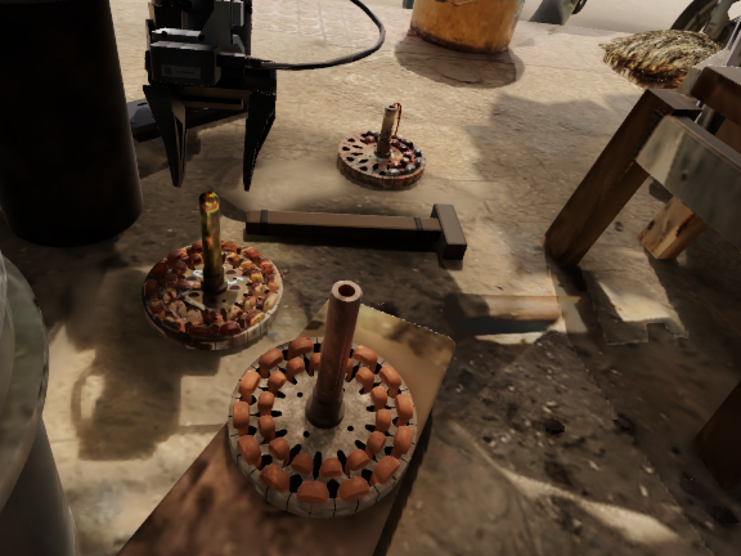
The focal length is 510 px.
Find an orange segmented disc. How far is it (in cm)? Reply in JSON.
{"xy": [328, 391], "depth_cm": 30.9}
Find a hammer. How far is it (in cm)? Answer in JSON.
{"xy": [272, 223], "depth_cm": 58.1}
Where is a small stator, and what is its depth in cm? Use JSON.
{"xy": [216, 278], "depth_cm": 48.5}
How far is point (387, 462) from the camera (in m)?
0.31
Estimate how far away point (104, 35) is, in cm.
45.0
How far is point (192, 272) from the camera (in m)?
0.51
